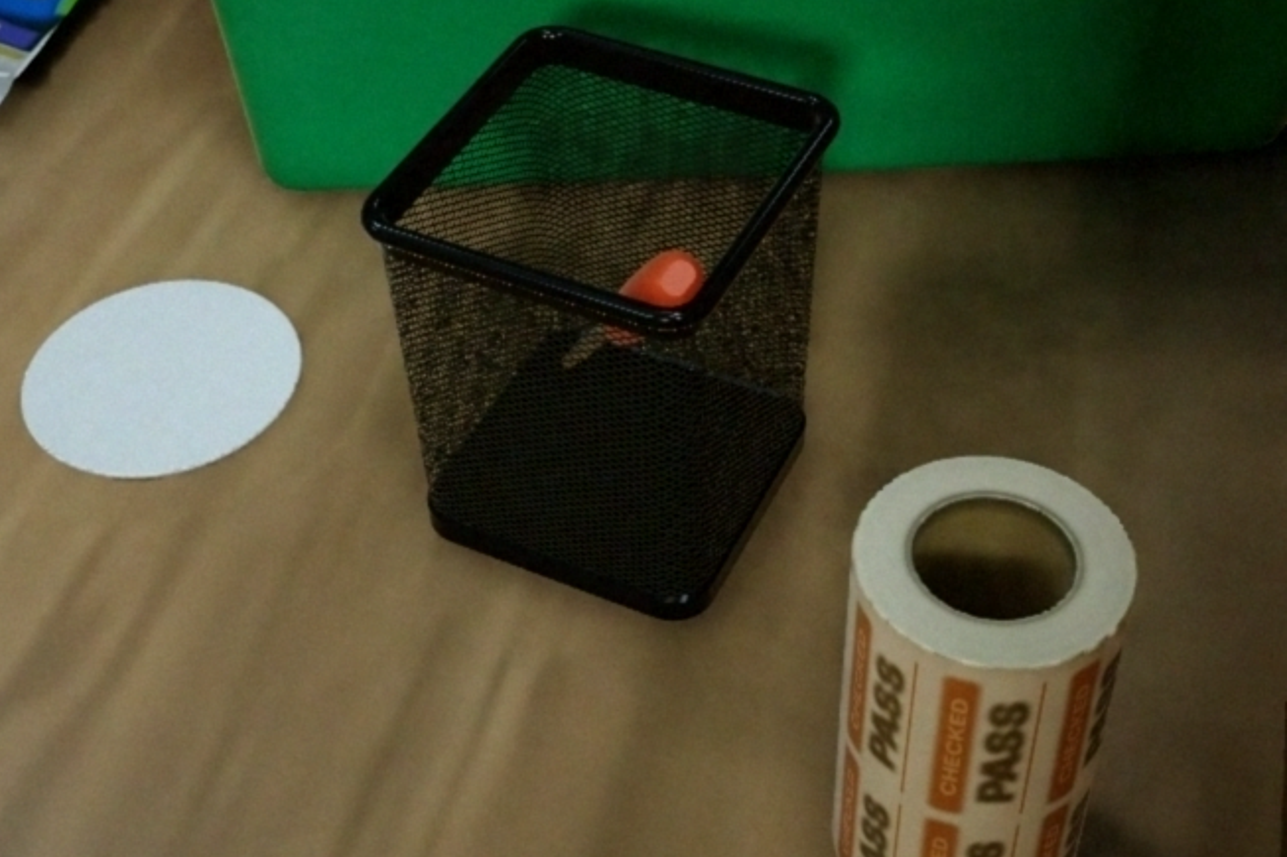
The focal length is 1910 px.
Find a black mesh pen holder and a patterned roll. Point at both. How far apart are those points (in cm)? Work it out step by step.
Black mesh pen holder: pixel (521, 523), depth ≈ 44.9 cm
Patterned roll: pixel (1000, 769), depth ≈ 32.5 cm
Difference in the image plane ≈ 8.8 cm
Depth difference = 44.9 - 32.5 = 12.4 cm
Straight-line distance = sqrt(difference in the image plane^2 + depth difference^2) = sqrt(8.8^2 + 12.4^2) = 15.2 cm
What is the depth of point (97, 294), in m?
0.524
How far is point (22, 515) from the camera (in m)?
0.465
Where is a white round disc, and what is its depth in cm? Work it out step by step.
Pixel: (129, 351)
Edge pixels: (23, 413), (299, 344)
Span in the image = sqrt((299 - 23)^2 + (413 - 344)^2) = 284 px
True span ≈ 7.2 cm
Distance from the camera = focal length * true span / span in the image = 1910 * 7.2 / 284 = 48.4 cm
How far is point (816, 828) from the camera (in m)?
0.387
